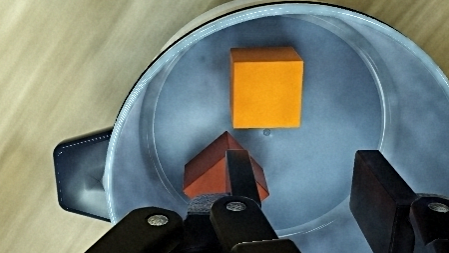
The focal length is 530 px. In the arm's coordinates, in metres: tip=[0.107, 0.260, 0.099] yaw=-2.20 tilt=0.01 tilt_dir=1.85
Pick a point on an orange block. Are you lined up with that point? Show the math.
Orange block: pixel (277, 85)
Where the gripper would land: (274, 113)
Gap right in the image ~ -0.003 m
Gap up in the image ~ 0.020 m
Image right, in the arm's axes = (cos(yaw), sin(yaw)) = (cos(-2.20), sin(-2.20)) = (-0.589, -0.808)
Image up, in the arm's axes = (-sin(yaw), cos(yaw)) = (0.808, -0.589)
Move = gap right * image right + gap up * image up = -0.003 * (-0.589, -0.808) + 0.020 * (0.808, -0.589) = (0.018, -0.009) m
Goal = tip + move = (0.107, 0.260) + (0.018, -0.009) = (0.125, 0.251) m
Distance to move = sqrt(0.018**2 + (-0.009)**2) = 0.02012 m
Lined up (within 0.02 m)? 0.02012 >= 0.02, so no
